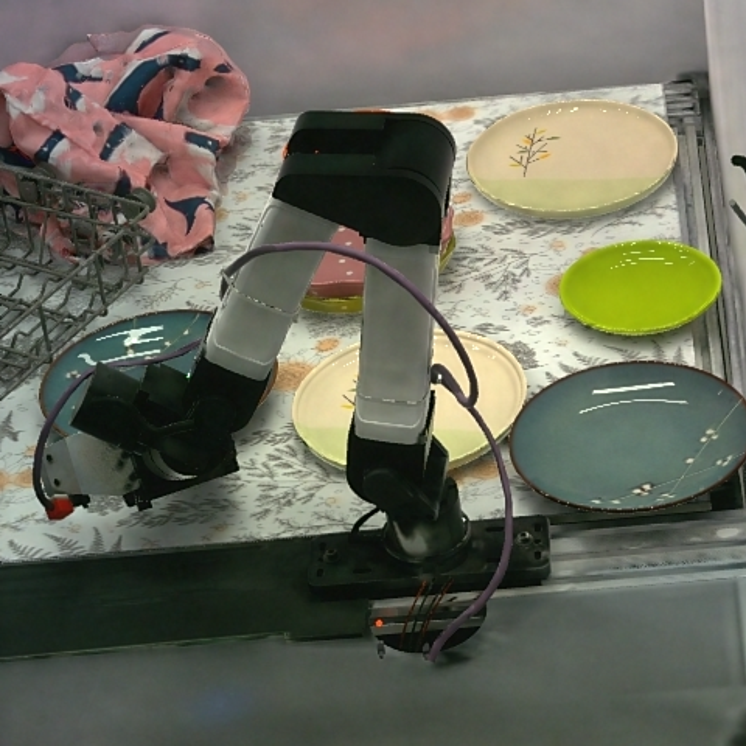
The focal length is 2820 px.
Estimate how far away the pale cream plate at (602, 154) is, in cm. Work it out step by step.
Real span ≈ 21.3 cm
Edges: (466, 159), (676, 159)
Apparent span = 676 - 466 = 210 px
Depth = focal length * real span / apparent span = 2820 * 21.3 / 210 = 286.0 cm
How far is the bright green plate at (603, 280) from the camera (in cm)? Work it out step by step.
Real span ≈ 15.0 cm
Edges: (559, 294), (720, 280)
Apparent span = sqrt((720 - 559)^2 + (294 - 280)^2) = 162 px
Depth = focal length * real span / apparent span = 2820 * 15.0 / 162 = 261.1 cm
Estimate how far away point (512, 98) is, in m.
2.965
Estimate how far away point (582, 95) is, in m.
2.958
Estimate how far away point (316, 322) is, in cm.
265.8
